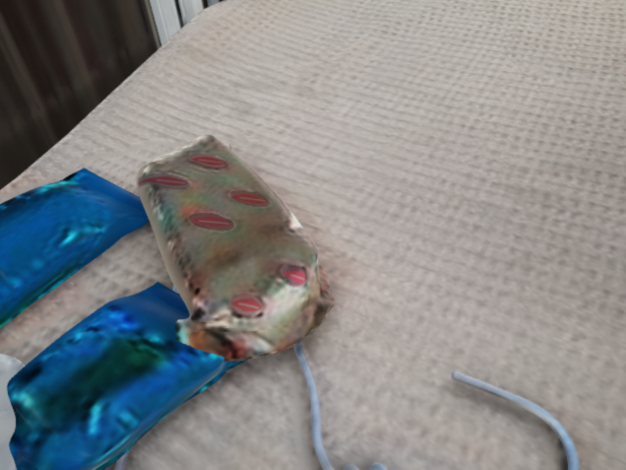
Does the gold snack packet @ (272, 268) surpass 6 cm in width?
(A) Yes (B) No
A
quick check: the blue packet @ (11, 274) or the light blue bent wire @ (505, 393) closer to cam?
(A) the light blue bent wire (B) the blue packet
A
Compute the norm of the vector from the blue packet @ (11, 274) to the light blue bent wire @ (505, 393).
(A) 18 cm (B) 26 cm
B
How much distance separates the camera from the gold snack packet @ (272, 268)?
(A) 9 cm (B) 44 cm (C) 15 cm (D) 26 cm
D
